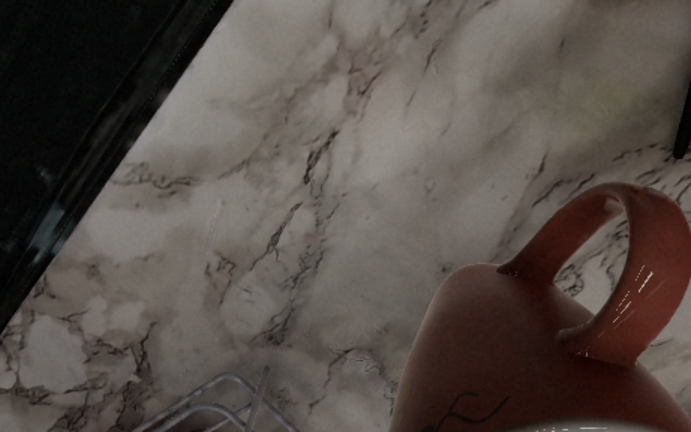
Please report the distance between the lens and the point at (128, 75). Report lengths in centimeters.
Approximately 29.1 centimeters
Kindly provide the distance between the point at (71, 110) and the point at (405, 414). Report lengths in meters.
Approximately 0.222 meters
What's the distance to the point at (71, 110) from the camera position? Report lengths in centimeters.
Approximately 29.7 centimeters
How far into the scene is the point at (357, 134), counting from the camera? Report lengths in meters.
Approximately 0.281 meters
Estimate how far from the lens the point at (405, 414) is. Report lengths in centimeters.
Approximately 15.3 centimeters
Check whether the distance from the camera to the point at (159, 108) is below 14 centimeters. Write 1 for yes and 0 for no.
0
